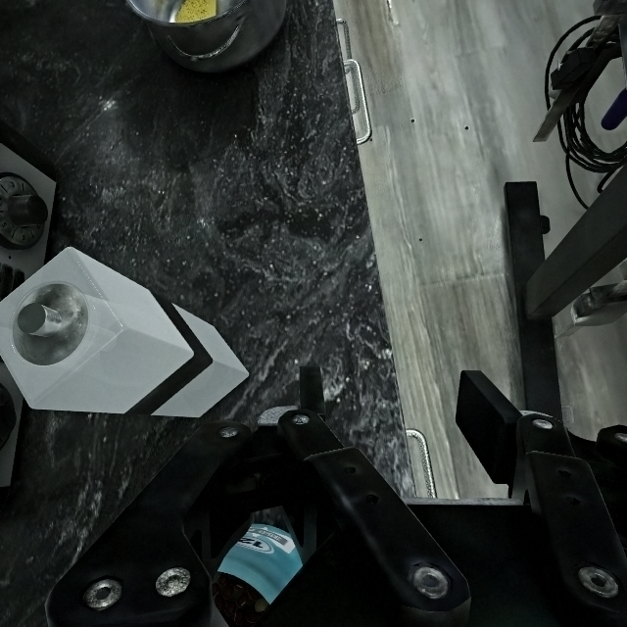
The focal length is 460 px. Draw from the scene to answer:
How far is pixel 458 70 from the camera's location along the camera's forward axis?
1318mm

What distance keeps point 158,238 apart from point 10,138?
0.381 feet

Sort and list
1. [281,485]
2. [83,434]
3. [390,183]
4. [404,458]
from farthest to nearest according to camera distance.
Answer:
[390,183], [83,434], [404,458], [281,485]

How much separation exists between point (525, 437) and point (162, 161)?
338mm

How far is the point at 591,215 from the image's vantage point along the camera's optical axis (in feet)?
2.156

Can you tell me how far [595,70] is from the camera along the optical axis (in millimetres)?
532

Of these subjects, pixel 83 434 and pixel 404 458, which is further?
pixel 83 434

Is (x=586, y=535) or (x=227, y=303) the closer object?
(x=586, y=535)

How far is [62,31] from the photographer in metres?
0.416

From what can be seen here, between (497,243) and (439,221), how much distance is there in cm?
15.6

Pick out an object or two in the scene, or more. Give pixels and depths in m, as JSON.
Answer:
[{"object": "dark brown beans", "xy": [220, 600], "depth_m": 0.268}]

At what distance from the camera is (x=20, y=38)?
0.423 meters

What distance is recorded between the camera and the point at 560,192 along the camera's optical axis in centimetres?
118.5

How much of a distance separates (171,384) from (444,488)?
0.983 meters

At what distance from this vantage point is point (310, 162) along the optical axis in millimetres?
342

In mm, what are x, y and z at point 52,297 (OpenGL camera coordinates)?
(-98, 6, -174)

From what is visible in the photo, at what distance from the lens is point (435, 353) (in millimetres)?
1141

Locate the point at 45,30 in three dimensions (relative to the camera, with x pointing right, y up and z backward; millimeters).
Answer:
(-244, 257, -420)
